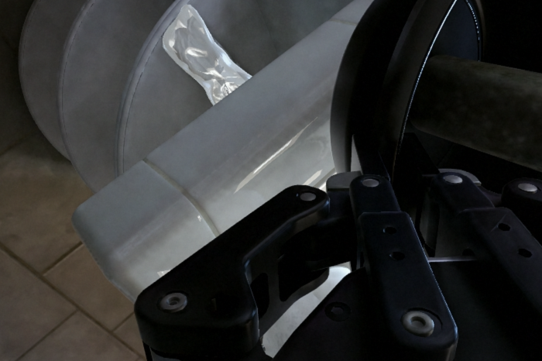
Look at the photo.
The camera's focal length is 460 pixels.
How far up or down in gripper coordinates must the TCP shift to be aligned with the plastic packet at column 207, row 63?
Down by 5.5 cm
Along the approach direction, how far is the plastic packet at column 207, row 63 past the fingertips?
38.8 cm
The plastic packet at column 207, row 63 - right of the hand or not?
No
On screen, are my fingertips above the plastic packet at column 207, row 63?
No
